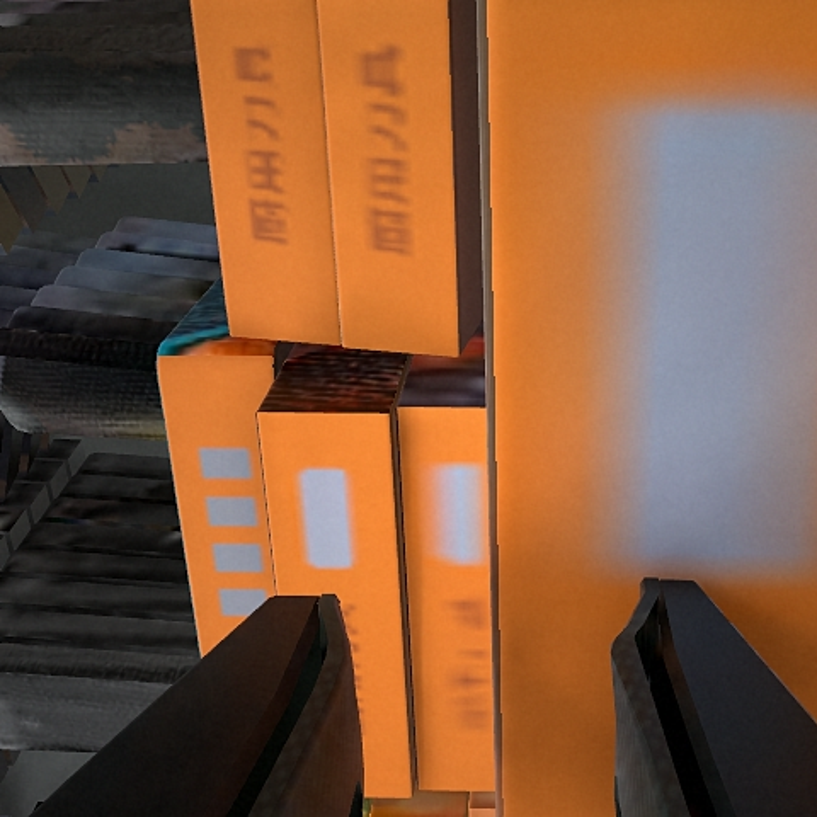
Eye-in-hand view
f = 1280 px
> With a tolerance of 33 mm, is the gripper pointed at the surface at (211, 131)?
no
> Is the surface at (14, 160) leftwards compared to the claw?
yes
> Do you know how far the fingertips are from the surface at (377, 234)? [mm]
roughly 213 mm
